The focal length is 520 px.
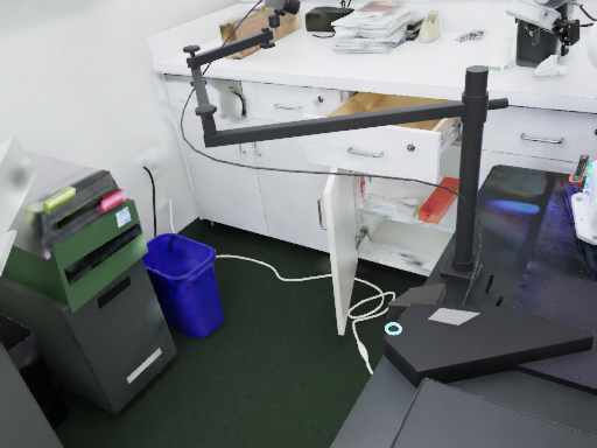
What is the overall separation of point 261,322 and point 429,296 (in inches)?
47.02

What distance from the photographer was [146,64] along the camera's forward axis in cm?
208.6

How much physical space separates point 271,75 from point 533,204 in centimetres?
102.2

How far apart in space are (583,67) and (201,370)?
1.547m

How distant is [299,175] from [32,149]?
94.0cm

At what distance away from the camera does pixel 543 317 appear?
820 mm

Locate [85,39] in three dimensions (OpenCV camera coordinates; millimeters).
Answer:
(-747, -649, 1842)

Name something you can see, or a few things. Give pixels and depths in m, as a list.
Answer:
- white cabinet door (343, 214): 1.716 m
- robot desk (461, 386): 0.778 m

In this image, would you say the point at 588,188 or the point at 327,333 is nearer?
the point at 588,188

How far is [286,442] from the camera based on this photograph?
1566mm

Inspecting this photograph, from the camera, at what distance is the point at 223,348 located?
6.305ft

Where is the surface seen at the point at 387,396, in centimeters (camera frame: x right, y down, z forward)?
(13.2, 25.5, 77.9)

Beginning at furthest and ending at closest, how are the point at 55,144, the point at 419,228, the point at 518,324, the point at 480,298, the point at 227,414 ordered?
1. the point at 419,228
2. the point at 55,144
3. the point at 227,414
4. the point at 480,298
5. the point at 518,324

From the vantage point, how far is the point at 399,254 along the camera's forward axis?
207.7 cm

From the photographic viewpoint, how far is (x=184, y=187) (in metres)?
2.415

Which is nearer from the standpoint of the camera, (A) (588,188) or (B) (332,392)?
(A) (588,188)

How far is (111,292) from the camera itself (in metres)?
1.536

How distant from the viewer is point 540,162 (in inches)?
59.09
